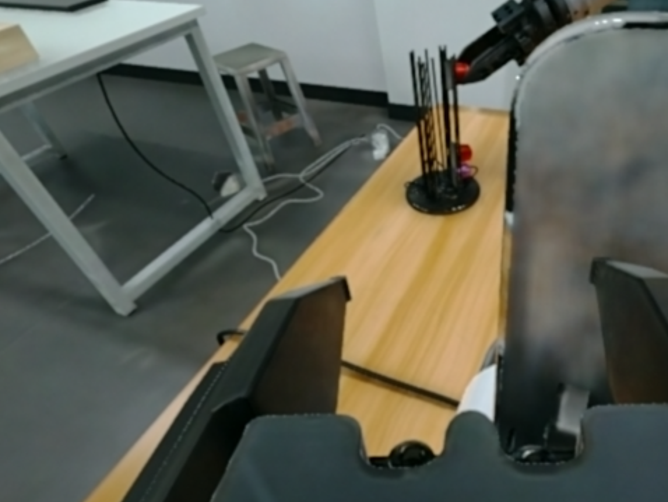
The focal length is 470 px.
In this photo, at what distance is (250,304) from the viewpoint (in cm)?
171.2

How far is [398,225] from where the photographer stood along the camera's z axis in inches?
25.23

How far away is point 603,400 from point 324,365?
0.094 meters

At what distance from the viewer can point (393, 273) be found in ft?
1.874

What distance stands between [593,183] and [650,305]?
0.041 meters

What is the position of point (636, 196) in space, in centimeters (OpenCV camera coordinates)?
(6.9, -1.3, 9.3)

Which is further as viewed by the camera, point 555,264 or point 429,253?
point 429,253

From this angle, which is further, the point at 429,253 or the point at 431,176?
the point at 431,176

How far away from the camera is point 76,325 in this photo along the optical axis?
1833 millimetres

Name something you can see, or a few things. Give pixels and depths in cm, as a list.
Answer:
- black capsule holder [429,192]: 65.1 cm

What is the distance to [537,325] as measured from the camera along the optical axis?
125 millimetres

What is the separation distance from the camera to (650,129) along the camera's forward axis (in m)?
0.085

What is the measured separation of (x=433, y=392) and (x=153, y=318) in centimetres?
150.2

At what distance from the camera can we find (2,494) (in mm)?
1388

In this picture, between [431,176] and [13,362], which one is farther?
[13,362]

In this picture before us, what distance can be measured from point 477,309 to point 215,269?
1512 mm

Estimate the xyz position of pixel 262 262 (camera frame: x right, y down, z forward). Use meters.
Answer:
(-0.223, 0.050, 1.876)

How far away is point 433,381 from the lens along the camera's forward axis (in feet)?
1.443
